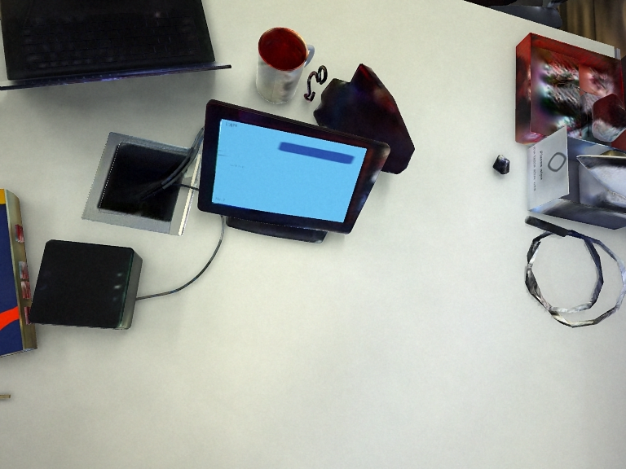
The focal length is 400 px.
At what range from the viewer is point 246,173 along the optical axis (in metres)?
0.607

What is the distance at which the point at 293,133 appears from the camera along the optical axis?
22.59 inches

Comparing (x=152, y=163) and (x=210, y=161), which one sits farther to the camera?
(x=152, y=163)

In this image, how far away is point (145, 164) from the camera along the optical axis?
69.4cm

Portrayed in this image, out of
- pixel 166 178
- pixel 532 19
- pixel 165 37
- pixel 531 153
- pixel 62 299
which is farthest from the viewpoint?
pixel 532 19

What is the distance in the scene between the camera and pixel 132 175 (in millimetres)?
685

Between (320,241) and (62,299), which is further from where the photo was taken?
(320,241)

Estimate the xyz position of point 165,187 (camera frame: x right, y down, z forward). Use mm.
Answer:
(-247, -79, 672)

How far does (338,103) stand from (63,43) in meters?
0.494

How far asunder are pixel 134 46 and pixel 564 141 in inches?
32.42

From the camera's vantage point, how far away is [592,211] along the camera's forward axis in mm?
791

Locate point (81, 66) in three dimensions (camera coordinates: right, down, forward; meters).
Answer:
(-0.405, -0.294, 0.698)

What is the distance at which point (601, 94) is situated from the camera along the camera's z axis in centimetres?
95.2

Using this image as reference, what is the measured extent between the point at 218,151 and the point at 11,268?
0.341 m

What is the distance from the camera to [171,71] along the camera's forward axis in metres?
0.546

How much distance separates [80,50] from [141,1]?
15.3 cm

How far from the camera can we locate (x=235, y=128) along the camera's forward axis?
1.850 feet
